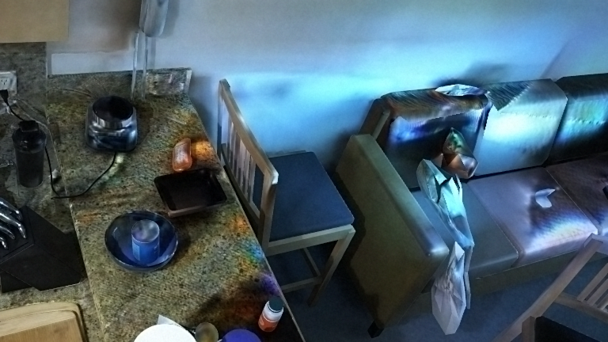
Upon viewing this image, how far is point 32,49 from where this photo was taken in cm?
185.4

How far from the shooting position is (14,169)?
195.6cm

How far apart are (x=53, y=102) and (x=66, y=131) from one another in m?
0.13

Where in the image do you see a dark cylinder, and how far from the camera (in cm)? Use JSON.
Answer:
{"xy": [32, 179], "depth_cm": 189.4}

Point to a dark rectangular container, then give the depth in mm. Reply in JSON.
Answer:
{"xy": [182, 187], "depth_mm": 1937}

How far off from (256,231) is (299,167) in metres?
0.41

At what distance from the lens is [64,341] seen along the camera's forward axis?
62.78 inches

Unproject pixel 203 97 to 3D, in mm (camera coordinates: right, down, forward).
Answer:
(-370, -268, 2320)

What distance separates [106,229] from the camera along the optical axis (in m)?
1.68

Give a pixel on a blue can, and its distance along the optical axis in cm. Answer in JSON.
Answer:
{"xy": [146, 233], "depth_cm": 164.6}

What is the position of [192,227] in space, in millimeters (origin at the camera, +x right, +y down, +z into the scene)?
(-324, 165, 1846)

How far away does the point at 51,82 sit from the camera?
1970 millimetres

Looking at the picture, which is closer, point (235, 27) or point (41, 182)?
point (41, 182)

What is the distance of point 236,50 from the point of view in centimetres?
221.6

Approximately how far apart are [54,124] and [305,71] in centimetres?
94.7

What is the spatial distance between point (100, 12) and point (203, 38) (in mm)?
361

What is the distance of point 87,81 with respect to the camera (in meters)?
2.02

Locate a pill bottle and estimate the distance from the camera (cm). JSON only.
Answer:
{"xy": [267, 314], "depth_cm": 162.4}

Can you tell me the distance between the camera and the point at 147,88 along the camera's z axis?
2.15 meters

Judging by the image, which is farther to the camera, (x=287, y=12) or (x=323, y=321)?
(x=323, y=321)
